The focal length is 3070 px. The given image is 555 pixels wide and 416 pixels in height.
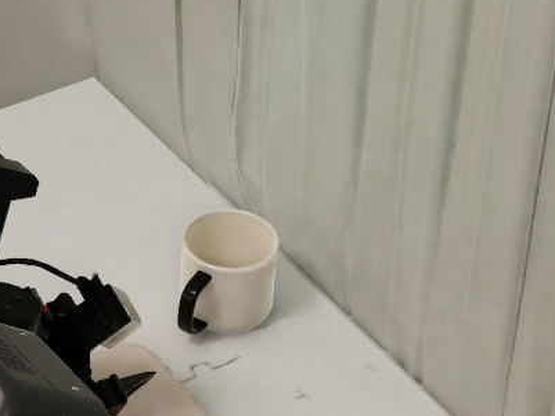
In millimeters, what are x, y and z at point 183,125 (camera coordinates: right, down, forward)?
(-97, -85, 3153)

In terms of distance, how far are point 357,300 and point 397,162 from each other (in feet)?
0.606

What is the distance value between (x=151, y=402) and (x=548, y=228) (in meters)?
0.432

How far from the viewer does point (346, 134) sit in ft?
9.484

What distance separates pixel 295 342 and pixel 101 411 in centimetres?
69.6

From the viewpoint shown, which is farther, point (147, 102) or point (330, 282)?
point (147, 102)

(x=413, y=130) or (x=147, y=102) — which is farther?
(x=147, y=102)

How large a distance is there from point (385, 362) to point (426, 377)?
0.184ft

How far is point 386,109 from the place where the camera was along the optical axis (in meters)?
2.819

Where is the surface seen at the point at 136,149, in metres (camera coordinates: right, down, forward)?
(-0.146, -0.060, 3.179)

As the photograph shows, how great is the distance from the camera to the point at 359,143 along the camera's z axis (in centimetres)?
289.0

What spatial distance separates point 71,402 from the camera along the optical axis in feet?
7.394

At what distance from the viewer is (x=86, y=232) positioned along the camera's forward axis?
306.8 centimetres

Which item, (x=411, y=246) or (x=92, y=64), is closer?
(x=411, y=246)

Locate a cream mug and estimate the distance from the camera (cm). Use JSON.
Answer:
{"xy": [242, 297], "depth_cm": 293.3}

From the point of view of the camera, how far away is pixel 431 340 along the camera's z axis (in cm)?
288.1

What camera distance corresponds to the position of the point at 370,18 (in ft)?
9.204

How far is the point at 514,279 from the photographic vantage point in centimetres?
273.7
